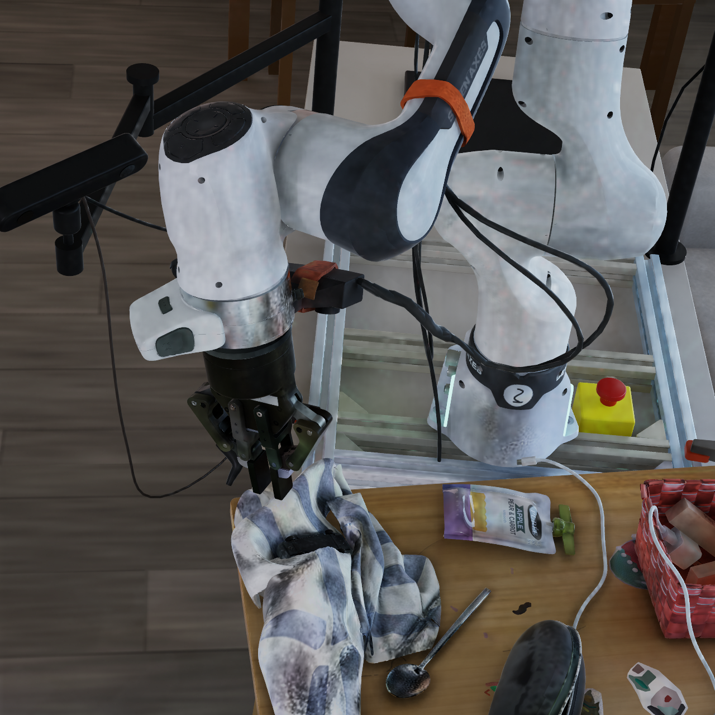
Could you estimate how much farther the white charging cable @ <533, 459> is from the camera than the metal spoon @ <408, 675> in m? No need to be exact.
0.2 m.
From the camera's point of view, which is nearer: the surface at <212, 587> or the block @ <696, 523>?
The block @ <696, 523>.
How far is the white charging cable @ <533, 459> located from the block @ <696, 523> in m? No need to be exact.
0.2 m.
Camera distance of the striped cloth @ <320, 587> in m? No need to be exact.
1.2 m.
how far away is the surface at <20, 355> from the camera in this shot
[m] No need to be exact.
2.9 m.
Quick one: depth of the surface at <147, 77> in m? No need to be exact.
1.6 m.
